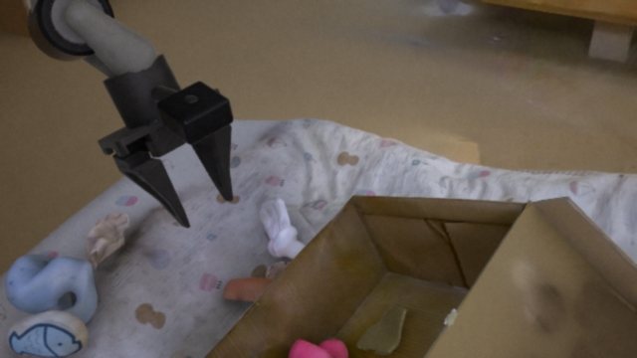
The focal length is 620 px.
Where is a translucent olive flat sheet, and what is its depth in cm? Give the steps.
Location: (377, 340)
Opposite edges: (372, 349), (406, 310)
Size in pixels = √((406 - 372)² + (349 - 310)²) = 52 px
True size ≈ 4.6 cm
Distance = focal length × true size / size in pixels = 620 × 4.6 / 52 = 54.8 cm
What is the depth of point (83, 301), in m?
0.557
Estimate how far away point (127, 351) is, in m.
0.581
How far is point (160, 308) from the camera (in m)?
0.612
